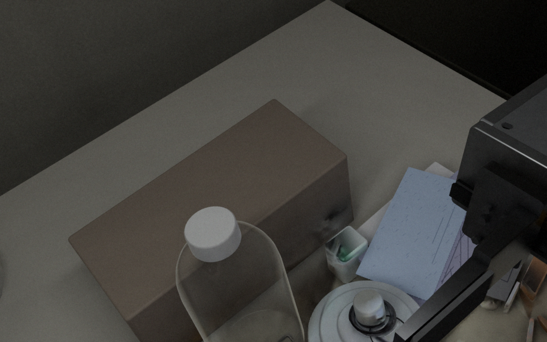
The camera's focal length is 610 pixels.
Prompt: Depth to the small white container at <354, 247>, please. In inches, please. Format: JSON
Response: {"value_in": 17.5}

Prompt: Distance of the point at <351, 299> from the lens (inches)? Format: JSON
Response: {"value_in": 15.9}

Prompt: Distance of the point at <395, 25> from camera < 10 in? Format: JSON
Response: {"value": false}

Prompt: What's the range from the camera to the point at <291, 19> (inches)? Format: JSON
Response: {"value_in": 37.5}

Prompt: How far into the scene is the point at <316, 109>, counting from the camera (inches)? Format: JSON
Response: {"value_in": 23.5}

Prompt: Work out how far the point at <81, 245> is from the camera's viewpoint. In inches, please. Format: JSON
Response: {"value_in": 16.9}

Prompt: Of the two, the point at <512, 149> and the point at <415, 59>, which is closest to the camera? Format: JSON
Response: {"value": "point at <512, 149>"}

